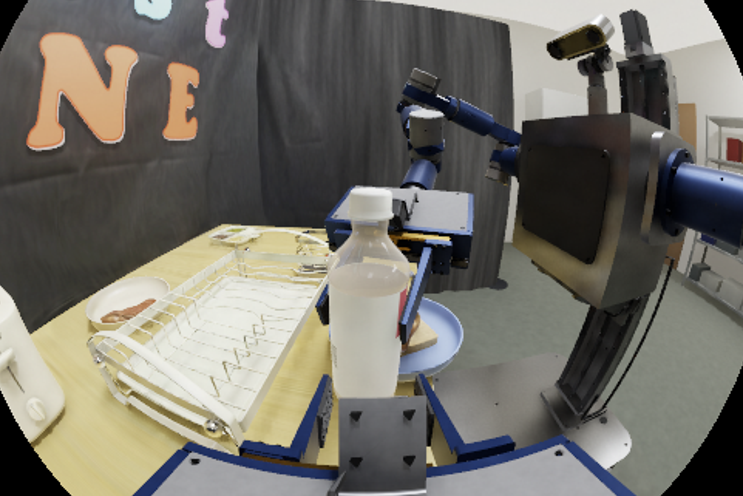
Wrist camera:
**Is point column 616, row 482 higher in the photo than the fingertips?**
Nope

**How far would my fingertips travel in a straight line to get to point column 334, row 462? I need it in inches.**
5.7

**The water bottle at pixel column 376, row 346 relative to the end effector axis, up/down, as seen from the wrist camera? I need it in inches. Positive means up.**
1.1

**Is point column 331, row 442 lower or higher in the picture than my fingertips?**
Lower

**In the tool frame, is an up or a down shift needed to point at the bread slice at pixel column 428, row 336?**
down

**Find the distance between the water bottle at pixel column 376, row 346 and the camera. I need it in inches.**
7.5

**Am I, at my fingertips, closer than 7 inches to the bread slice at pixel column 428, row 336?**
Nope

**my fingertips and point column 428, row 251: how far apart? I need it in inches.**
5.2

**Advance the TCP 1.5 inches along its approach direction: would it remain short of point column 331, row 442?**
Yep

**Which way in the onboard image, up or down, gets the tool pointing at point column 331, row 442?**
down

